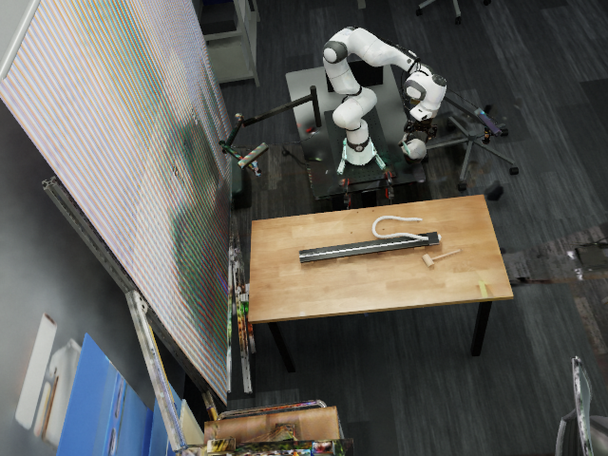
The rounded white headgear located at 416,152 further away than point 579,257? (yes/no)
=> No
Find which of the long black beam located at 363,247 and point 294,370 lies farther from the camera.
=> Point 294,370
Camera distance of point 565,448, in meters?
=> 2.32 metres
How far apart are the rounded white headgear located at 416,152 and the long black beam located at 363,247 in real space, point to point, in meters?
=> 0.59 metres
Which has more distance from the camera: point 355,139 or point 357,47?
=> Point 355,139
